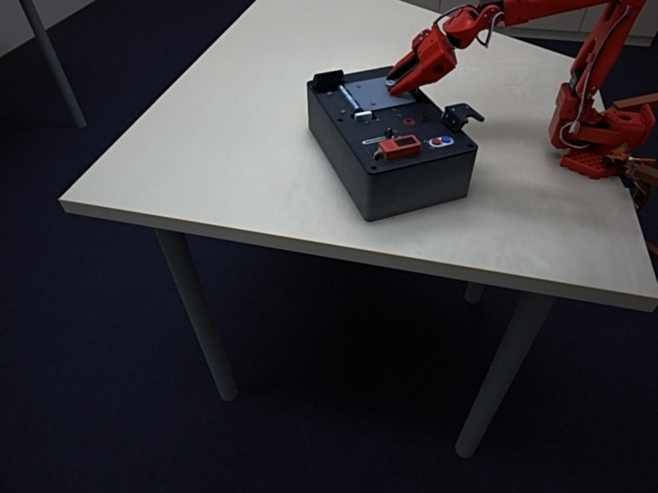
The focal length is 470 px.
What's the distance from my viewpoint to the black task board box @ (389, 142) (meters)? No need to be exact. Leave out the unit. 0.6
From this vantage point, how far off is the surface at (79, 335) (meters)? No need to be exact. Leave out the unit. 1.4
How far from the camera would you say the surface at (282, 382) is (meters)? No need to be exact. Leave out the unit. 1.3
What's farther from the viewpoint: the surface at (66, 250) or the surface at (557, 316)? surface at (66, 250)
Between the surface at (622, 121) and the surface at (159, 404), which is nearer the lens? surface at (622, 121)
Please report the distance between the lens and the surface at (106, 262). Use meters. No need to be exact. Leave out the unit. 1.6
